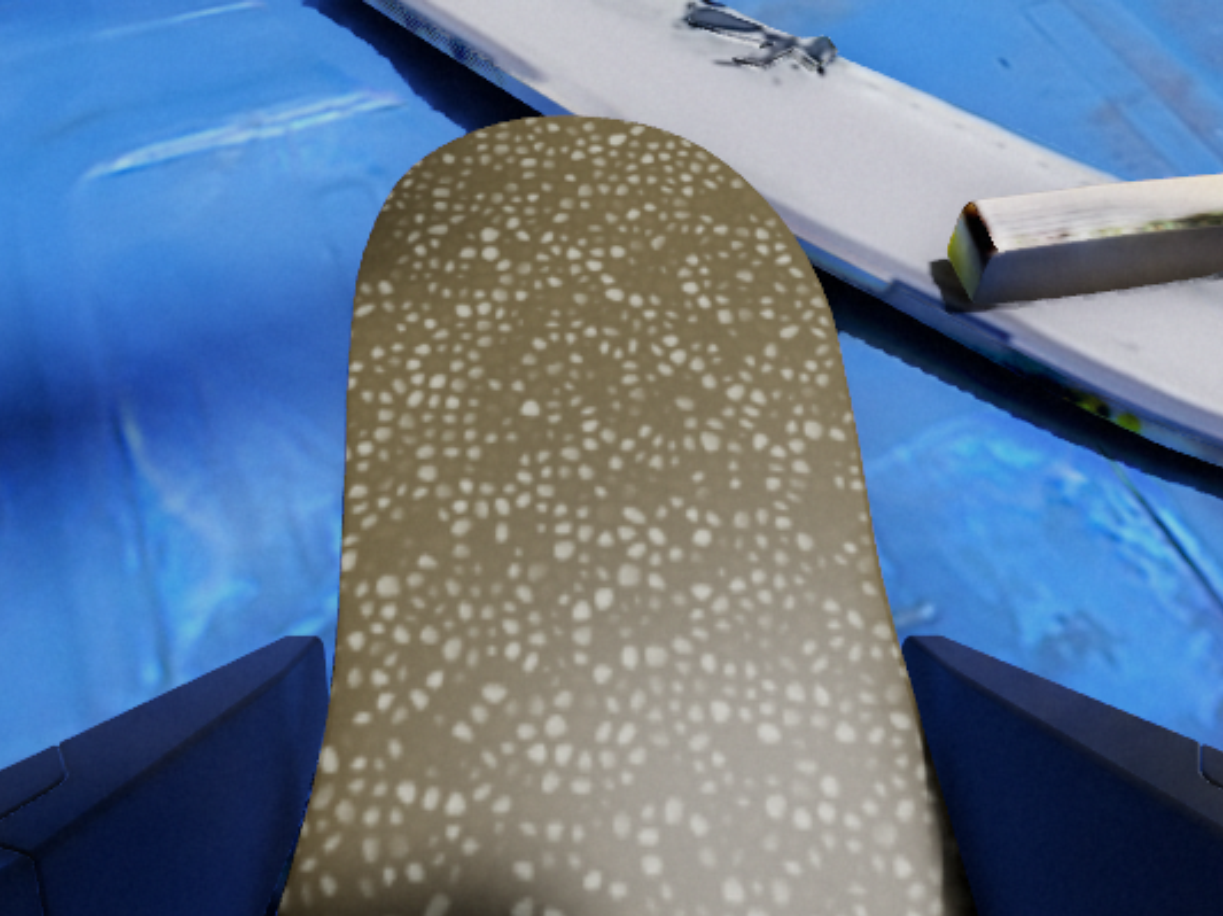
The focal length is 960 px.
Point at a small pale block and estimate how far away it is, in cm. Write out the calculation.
Pixel: (1189, 212)
Edge pixels: (1122, 181), (1137, 286)
Span in the image = √((1137 − 1122)² + (286 − 181)²) = 106 px
True span ≈ 1.7 cm
Depth = focal length × true span / span in the image = 960 × 1.7 / 106 = 15.4 cm
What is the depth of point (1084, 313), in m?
0.15
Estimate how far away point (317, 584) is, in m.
0.14
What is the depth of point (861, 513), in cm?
11.3
